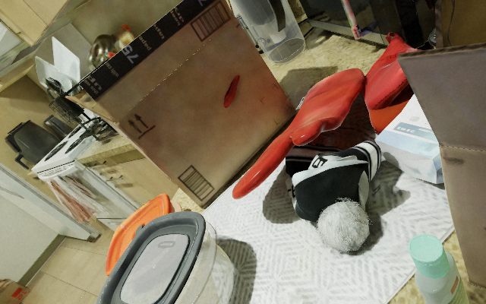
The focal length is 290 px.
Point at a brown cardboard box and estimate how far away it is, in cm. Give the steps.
Pixel: (199, 58)
Edge pixels: (136, 38), (255, 154)
Apparent size = √((255 - 136)² + (154 - 38)²) = 166 px
Real size ≈ 32.5 cm
Depth = focal length × real size / apparent size = 290 × 32.5 / 166 = 56.8 cm
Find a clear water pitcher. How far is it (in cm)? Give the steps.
Pixel: (268, 26)
Edge pixels: (253, 35), (291, 11)
Apparent size = √((291 - 253)² + (35 - 11)²) = 45 px
Real size ≈ 13.7 cm
Depth = focal length × real size / apparent size = 290 × 13.7 / 45 = 88.3 cm
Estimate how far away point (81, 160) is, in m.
1.716
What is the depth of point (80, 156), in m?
1.731
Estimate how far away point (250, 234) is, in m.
0.478
